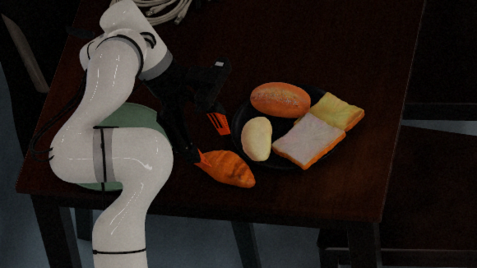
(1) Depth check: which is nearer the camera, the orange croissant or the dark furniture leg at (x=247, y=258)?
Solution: the orange croissant
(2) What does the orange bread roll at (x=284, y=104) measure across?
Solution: about 0.07 m
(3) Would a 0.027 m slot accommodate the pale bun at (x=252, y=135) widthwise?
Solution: no
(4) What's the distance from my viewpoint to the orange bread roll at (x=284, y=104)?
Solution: about 4.53 m
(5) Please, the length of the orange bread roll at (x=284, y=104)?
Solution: about 0.14 m
